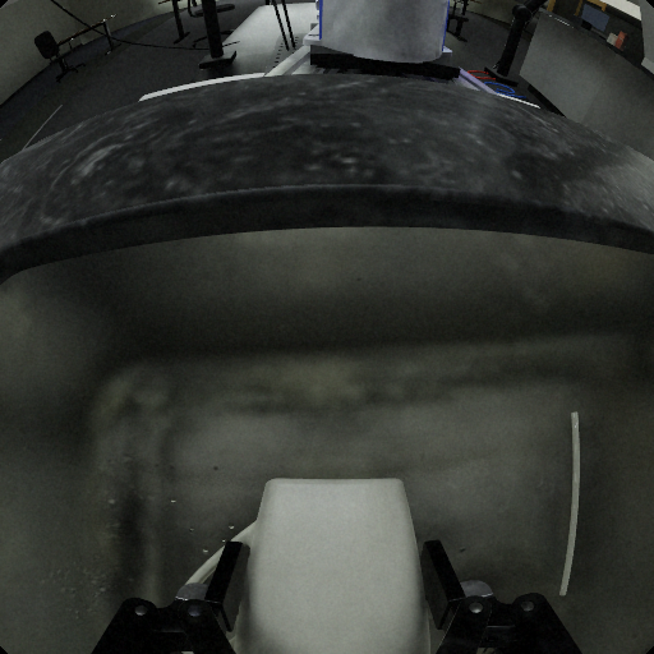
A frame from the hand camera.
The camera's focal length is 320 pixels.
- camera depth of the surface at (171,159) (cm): 7.8
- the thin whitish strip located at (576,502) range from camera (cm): 15.7
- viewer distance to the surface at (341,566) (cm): 9.0
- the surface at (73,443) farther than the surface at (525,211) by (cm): 5.9
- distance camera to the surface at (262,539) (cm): 9.9
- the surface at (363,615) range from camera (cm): 7.7
